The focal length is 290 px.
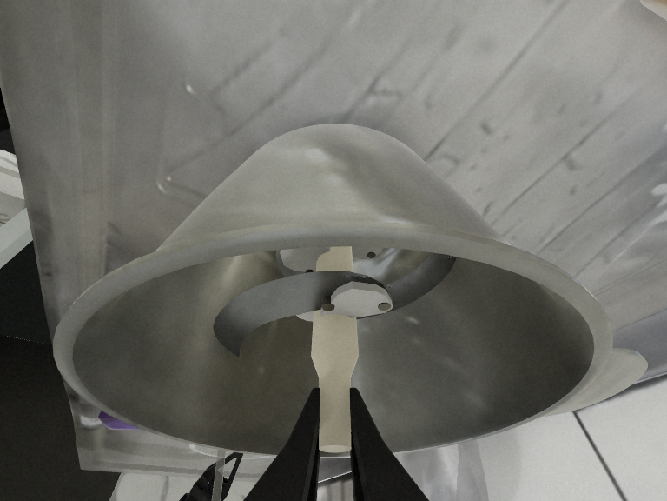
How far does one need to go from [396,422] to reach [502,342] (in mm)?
85

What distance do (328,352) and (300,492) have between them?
0.188ft

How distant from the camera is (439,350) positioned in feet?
0.595

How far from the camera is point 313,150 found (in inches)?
4.12

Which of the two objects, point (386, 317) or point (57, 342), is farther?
point (386, 317)

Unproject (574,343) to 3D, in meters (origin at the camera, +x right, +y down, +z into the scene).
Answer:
(0.078, 0.030, 0.092)

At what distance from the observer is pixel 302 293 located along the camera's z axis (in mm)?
131

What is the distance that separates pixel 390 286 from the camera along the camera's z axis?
0.530 ft

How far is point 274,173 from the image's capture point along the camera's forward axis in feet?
0.300

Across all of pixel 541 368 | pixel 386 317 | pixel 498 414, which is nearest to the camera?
pixel 541 368

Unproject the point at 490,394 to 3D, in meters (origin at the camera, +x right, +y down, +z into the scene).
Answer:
(0.080, 0.074, 0.146)

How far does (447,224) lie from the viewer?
70 mm

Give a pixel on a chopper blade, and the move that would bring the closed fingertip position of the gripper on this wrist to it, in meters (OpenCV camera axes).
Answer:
(324,287), offset (-0.005, -0.046, 0.006)

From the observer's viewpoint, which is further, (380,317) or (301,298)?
(380,317)

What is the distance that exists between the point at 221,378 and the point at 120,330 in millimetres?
84

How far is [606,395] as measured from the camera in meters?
0.118

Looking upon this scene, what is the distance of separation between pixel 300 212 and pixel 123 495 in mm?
1192

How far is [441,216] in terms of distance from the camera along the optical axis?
73mm
